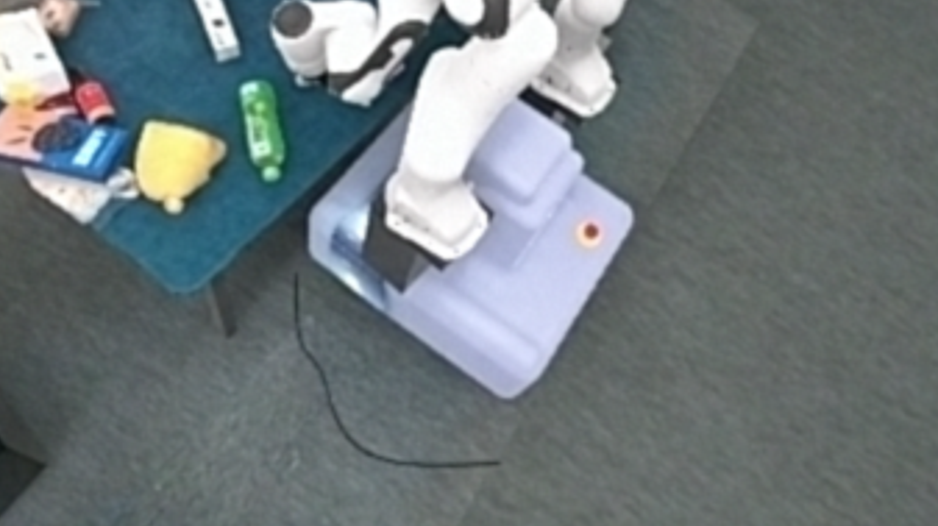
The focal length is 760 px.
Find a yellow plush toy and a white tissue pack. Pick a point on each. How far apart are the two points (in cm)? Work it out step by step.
Yellow plush toy: at (171, 148), depth ≈ 145.5 cm
White tissue pack: at (18, 59), depth ≈ 147.0 cm
Difference in the image plane ≈ 35.0 cm
Depth difference = 147.0 - 145.5 = 1.5 cm
Distance = √(difference in the image plane² + depth difference²) = √(35.0² + 1.5²) = 35.0 cm
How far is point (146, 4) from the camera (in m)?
1.691
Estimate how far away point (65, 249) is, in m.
2.138
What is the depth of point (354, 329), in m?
2.209
